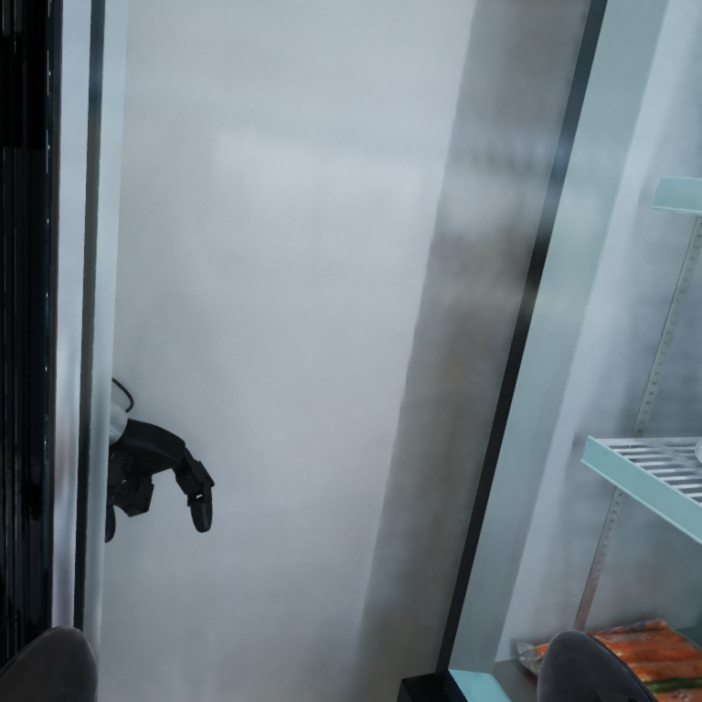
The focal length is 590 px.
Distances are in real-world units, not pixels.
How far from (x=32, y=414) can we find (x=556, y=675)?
29.3cm

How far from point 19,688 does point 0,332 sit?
24.8 centimetres

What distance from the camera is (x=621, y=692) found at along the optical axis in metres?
0.114

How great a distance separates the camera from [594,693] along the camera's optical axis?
0.375 ft

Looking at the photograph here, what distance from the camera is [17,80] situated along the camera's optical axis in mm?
278

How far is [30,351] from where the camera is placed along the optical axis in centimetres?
31.2

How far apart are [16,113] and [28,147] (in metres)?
0.016

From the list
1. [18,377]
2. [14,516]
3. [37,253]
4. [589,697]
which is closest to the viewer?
[589,697]

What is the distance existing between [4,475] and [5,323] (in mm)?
92

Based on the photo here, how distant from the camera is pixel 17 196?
11.50 inches

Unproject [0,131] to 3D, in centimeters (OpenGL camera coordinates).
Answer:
(-17.0, 10.6, -28.8)

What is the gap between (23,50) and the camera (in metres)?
0.273

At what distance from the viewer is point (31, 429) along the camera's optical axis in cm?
32.4

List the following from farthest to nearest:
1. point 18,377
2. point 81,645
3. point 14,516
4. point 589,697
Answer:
point 14,516
point 18,377
point 81,645
point 589,697

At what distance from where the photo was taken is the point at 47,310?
30.3 cm

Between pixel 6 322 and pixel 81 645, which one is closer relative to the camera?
pixel 81 645

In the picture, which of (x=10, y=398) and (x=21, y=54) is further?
(x=10, y=398)

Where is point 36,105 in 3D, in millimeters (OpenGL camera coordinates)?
(-148, 115, -278)

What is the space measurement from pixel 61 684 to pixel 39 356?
0.224m

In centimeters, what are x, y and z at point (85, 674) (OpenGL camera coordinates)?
(-5.8, -7.1, -13.1)

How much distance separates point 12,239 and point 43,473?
126 millimetres

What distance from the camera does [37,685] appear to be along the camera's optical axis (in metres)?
0.119

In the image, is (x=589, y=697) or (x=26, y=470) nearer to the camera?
(x=589, y=697)
